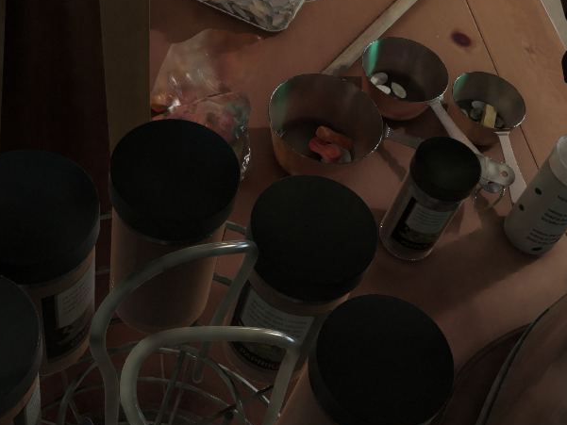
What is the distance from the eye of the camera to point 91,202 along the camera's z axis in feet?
0.83

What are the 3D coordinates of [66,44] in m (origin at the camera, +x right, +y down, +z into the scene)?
(-0.165, -0.128, 0.609)

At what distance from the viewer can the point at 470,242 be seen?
1.889ft

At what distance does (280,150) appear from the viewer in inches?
21.85

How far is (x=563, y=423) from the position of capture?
36.1 centimetres

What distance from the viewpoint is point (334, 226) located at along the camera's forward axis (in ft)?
0.87

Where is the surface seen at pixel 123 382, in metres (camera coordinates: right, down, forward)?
(-0.039, 0.042, 0.199)

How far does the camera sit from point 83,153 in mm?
555

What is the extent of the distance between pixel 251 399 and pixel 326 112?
32.0 centimetres

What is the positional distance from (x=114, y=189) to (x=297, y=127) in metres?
0.35

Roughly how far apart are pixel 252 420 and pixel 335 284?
241 mm

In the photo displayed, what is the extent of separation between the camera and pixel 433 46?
69.0cm

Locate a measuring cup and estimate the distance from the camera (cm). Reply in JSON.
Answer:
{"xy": [422, 74], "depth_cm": 64.6}

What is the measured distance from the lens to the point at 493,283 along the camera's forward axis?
0.56m

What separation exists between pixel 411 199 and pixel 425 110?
157mm
